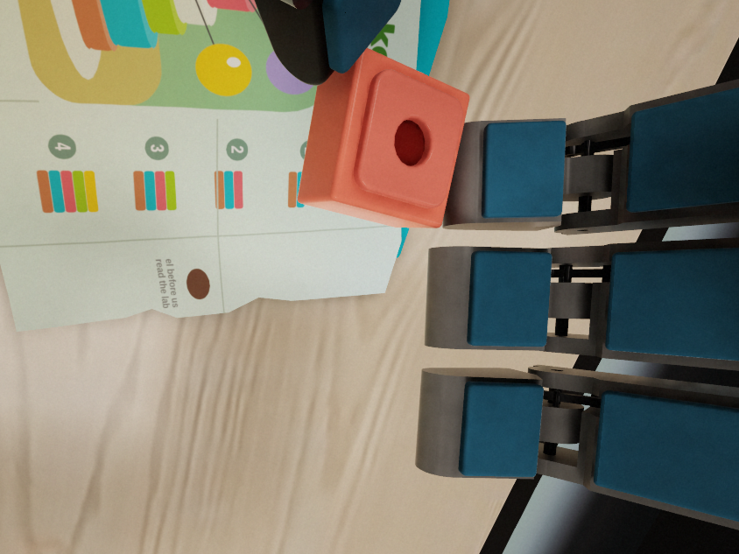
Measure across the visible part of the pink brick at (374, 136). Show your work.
True size ≈ 3.5 cm
Edges: (310, 122), (456, 154)
Size in the image = √((456 - 310)² + (154 - 122)²) = 149 px
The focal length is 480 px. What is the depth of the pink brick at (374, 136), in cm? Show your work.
Distance from the camera = focal length × true size / size in the image = 480 × 3.5 / 149 = 11.3 cm
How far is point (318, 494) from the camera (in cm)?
33.8
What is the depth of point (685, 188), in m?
0.100
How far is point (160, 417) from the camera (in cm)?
27.3
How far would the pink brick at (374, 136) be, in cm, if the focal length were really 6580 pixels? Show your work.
Distance from the camera = focal length × true size / size in the image = 6580 × 3.5 / 149 = 154.6 cm
